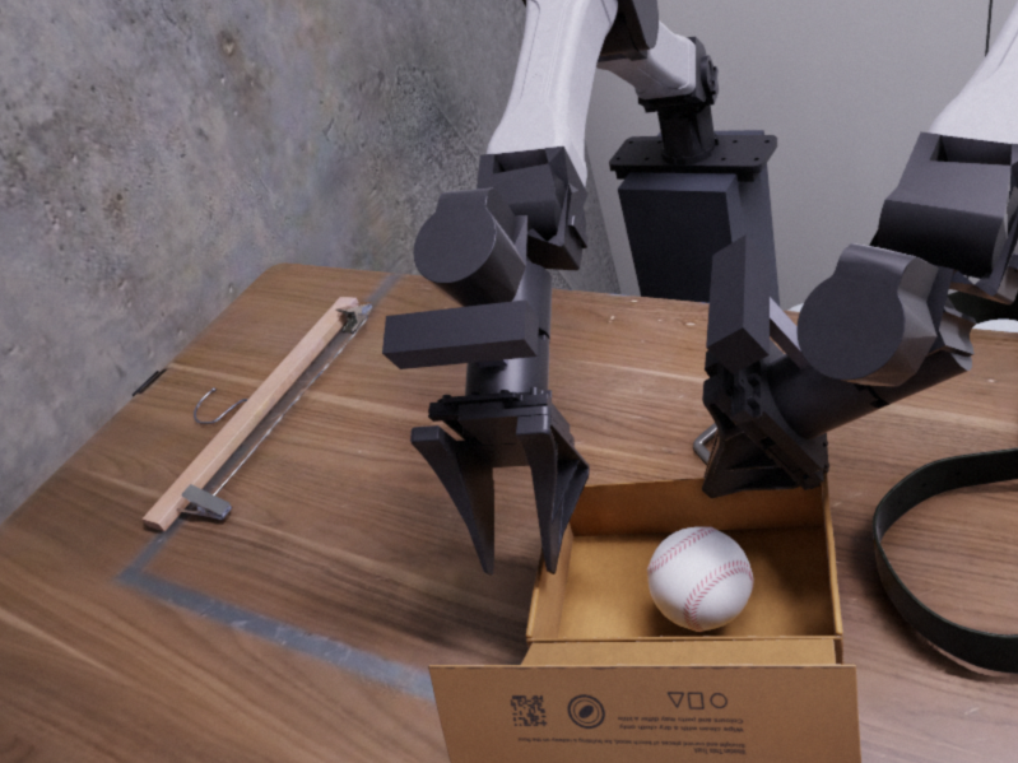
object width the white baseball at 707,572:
7.0 cm
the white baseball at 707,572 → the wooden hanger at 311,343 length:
59.4 cm
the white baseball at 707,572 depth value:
58.5 cm
